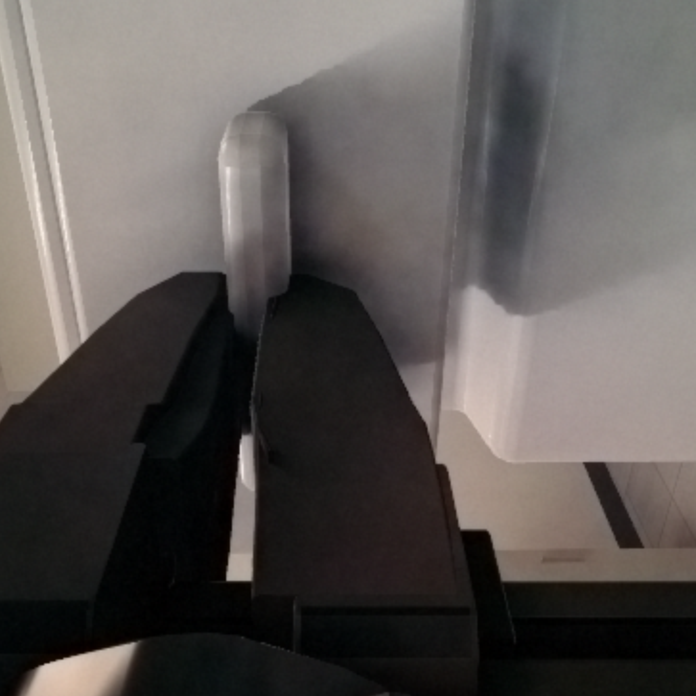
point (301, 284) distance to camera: 8.4 centimeters.
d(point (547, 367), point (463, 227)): 3.3 centimeters.
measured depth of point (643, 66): 11.6 centimeters.
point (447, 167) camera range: 8.4 centimeters.
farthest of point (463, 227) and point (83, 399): Point (463, 227).
